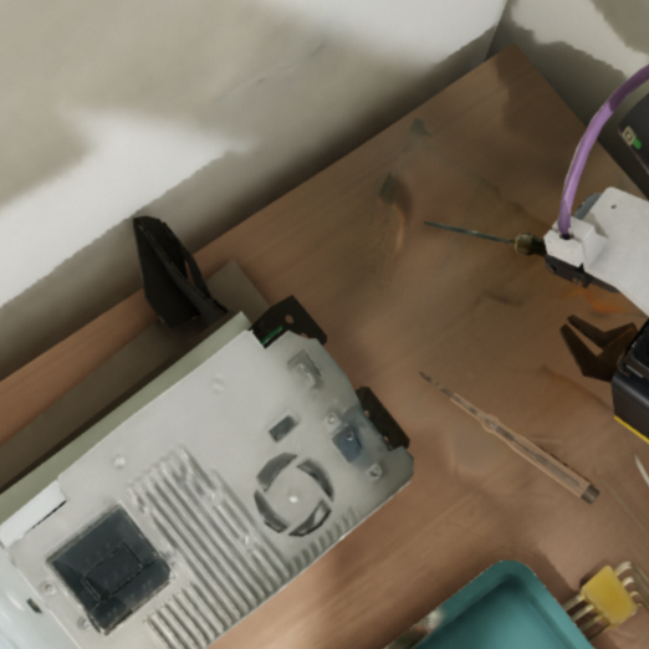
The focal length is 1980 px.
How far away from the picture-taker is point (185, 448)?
0.94 metres

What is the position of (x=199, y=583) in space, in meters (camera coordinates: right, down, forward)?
(-0.058, 0.121, 0.920)

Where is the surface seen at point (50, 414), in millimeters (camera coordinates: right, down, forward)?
(-157, 52, 1133)

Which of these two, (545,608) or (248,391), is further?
(545,608)

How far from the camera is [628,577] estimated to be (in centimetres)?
114.1

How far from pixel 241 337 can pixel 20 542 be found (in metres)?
0.15

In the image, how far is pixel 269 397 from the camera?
954 millimetres

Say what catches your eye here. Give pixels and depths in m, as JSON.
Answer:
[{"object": "clear screwdriver", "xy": [537, 451], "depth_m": 1.161}, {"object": "small screwdriver", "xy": [531, 248], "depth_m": 1.210}]

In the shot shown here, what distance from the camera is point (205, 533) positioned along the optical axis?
92.9 cm

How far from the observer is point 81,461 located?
92.0cm

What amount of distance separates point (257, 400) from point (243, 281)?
0.785 ft

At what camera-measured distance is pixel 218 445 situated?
3.085 feet

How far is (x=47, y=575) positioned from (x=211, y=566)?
0.08 m

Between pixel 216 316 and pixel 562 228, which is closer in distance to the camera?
pixel 562 228

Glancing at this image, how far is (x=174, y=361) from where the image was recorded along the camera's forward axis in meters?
1.11

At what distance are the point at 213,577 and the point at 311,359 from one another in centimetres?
11.8

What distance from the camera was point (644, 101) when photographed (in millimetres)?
952

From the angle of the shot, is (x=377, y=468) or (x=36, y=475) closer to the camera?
(x=377, y=468)
